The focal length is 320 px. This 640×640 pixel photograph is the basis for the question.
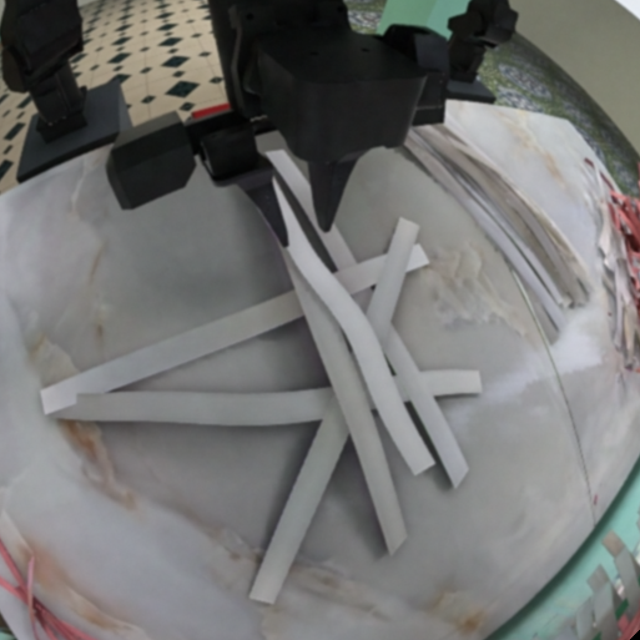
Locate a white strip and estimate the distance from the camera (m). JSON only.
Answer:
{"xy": [357, 331], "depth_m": 0.211}

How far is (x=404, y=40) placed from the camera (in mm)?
85

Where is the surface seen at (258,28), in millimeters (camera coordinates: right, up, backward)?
(-22, 112, -84)

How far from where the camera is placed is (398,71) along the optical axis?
0.249 ft

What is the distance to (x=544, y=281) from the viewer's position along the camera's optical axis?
0.924 ft

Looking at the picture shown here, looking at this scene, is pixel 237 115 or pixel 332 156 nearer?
pixel 332 156

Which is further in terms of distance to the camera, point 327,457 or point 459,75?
point 459,75

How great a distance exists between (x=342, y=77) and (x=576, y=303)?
0.373 m

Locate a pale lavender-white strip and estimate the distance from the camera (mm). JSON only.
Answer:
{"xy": [480, 218], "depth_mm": 291}

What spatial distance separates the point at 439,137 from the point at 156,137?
12.92 inches

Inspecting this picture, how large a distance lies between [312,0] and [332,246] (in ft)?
0.580

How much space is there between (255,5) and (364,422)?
0.229m

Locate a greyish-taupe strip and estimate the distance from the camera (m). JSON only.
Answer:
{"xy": [503, 187], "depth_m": 0.303}

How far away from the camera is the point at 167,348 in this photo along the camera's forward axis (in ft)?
0.654

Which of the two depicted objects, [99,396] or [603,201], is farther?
[603,201]

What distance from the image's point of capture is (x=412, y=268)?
0.253 metres

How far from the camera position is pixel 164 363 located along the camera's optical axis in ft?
0.641

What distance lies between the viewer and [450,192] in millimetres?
296

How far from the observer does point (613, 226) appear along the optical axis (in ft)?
1.203

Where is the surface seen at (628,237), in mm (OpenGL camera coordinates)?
(544, 137, -356)
